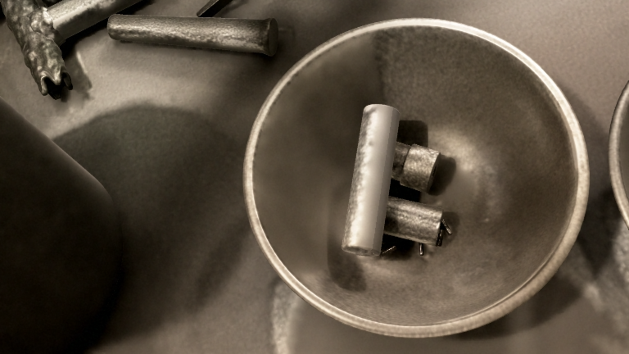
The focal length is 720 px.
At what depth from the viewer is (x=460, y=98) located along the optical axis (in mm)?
486

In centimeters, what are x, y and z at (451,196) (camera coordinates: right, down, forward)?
(9.3, 1.3, 48.6)

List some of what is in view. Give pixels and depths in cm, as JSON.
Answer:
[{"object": "short metal rod", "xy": [258, 29], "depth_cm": 52.5}]

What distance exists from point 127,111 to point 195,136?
0.060 m

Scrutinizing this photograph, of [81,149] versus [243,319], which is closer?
[243,319]

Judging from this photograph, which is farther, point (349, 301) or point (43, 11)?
point (43, 11)

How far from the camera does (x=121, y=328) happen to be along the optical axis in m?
0.485

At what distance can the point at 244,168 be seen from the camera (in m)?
0.440

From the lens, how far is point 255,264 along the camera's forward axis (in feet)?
1.602

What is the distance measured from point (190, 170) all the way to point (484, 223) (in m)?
0.211

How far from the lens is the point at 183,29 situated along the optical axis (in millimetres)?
538

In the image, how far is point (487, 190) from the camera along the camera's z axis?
1.571 feet

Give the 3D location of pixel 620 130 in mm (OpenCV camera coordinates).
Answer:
(178, -27, 418)

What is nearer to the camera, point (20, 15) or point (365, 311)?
point (365, 311)

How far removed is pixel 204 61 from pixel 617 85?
0.302 metres

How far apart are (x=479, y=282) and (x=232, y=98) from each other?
0.226 m

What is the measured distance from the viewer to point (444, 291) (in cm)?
44.6

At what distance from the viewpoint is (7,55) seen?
579 millimetres
